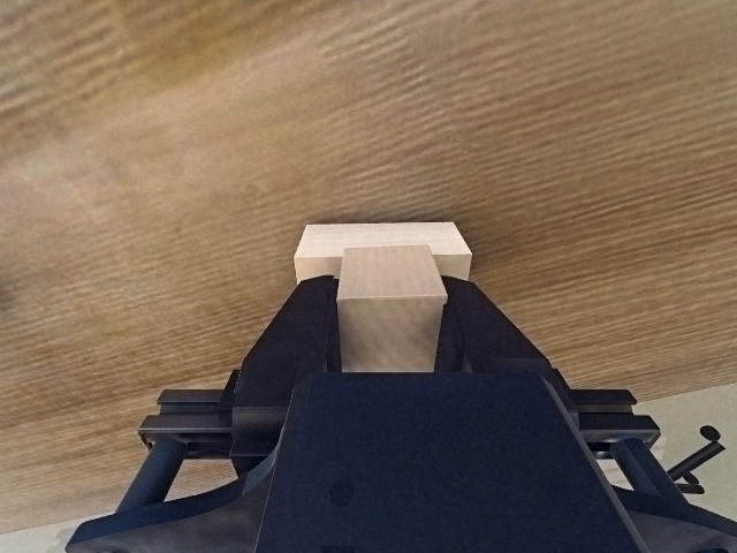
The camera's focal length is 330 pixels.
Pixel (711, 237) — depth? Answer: Approximately 14.6 centimeters.
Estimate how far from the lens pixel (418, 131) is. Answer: Approximately 12.2 centimeters.
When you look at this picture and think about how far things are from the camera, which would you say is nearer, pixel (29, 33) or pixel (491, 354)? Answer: Pixel (491, 354).
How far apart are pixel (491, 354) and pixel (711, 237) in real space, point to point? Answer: Approximately 15.2 centimeters.
